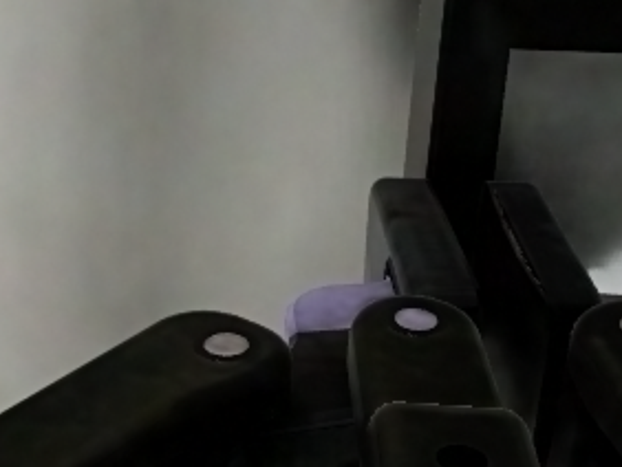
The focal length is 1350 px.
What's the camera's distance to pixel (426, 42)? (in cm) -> 17.1
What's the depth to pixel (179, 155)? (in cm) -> 19.6
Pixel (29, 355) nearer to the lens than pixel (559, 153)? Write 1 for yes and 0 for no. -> 0
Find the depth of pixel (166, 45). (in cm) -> 18.9
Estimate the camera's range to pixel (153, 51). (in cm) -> 18.9
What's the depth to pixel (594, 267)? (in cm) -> 18.0
